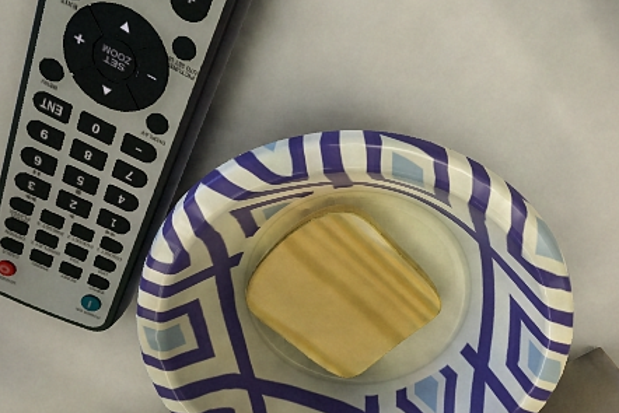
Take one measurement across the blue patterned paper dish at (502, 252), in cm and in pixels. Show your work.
True size ≈ 14.3 cm
Edge pixels: (137, 311), (573, 311)
Apparent size = 573 − 137 = 436 px
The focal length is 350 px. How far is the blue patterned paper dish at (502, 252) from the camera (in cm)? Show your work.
Depth = focal length × true size ÷ apparent size = 350 × 14.3 ÷ 436 = 11.5 cm
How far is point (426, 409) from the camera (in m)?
0.153
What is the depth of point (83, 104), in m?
0.108
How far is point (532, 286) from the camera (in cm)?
11.4
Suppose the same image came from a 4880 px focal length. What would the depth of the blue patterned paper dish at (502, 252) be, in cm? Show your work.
Depth = focal length × true size ÷ apparent size = 4880 × 14.3 ÷ 436 = 160.1 cm
